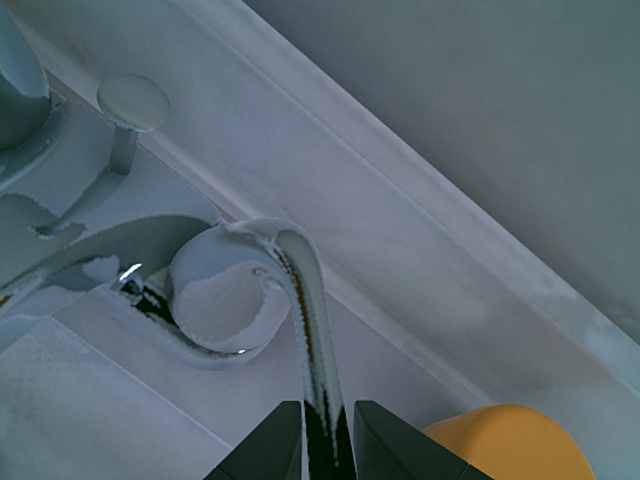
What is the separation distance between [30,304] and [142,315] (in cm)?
4.9

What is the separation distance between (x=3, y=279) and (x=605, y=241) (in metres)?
0.176

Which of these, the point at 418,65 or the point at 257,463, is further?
the point at 418,65

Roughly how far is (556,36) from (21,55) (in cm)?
14.6

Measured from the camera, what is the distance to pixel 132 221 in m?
0.138

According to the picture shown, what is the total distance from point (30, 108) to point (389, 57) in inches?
4.41

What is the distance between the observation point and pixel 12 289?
10.0cm

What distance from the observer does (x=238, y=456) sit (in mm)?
74

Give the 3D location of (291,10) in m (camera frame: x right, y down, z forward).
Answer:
(-0.010, -0.076, 0.159)

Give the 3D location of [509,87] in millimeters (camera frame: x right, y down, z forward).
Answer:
(56, -45, 144)

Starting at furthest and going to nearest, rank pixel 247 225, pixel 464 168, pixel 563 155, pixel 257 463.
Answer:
pixel 464 168
pixel 563 155
pixel 247 225
pixel 257 463

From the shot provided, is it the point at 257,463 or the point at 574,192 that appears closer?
the point at 257,463

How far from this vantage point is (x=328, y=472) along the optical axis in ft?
0.306

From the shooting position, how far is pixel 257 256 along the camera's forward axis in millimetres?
120

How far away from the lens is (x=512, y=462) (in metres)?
0.166

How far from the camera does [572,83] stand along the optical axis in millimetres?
136

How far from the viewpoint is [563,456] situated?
0.178 m
